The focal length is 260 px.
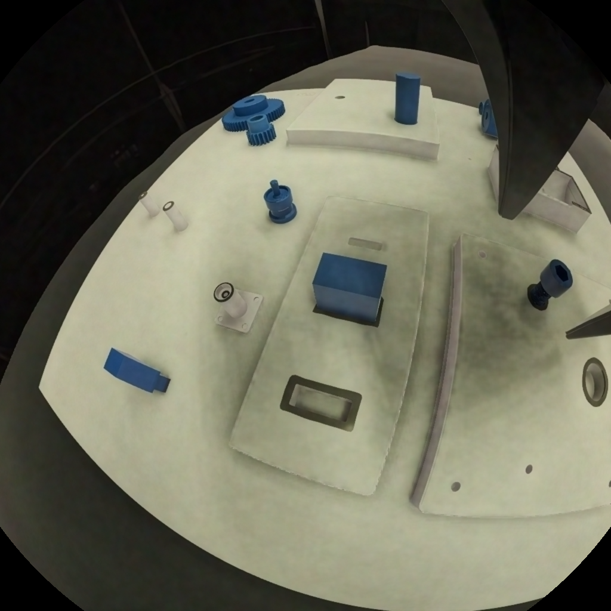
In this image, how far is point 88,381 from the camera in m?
0.104

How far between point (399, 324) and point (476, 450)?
0.168 ft

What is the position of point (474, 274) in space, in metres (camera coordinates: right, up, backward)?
(0.068, 0.013, -0.089)

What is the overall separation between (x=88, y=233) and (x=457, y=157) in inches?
12.23

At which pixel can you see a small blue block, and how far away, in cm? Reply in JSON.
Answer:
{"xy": [129, 370], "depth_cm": 7.9}

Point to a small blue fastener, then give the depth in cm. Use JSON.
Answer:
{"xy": [557, 271], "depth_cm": 6.7}

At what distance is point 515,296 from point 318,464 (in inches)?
3.83

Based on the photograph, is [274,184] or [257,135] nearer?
[274,184]

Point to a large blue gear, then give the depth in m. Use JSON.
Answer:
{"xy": [243, 110], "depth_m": 0.186}

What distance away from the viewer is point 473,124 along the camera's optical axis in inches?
6.31

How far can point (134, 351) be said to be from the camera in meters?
0.108

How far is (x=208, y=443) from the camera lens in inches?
3.32

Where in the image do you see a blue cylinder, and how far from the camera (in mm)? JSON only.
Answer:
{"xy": [403, 106], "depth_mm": 128}

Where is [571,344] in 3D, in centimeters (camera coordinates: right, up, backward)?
(11.1, -1.6, -6.7)

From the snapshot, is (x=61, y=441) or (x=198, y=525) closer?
(x=198, y=525)

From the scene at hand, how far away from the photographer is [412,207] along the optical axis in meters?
0.120

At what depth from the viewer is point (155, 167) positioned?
19.9cm

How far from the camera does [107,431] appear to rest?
0.296 ft

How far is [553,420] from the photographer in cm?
5.7

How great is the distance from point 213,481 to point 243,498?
1.3 cm

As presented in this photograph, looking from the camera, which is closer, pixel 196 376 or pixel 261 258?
pixel 196 376
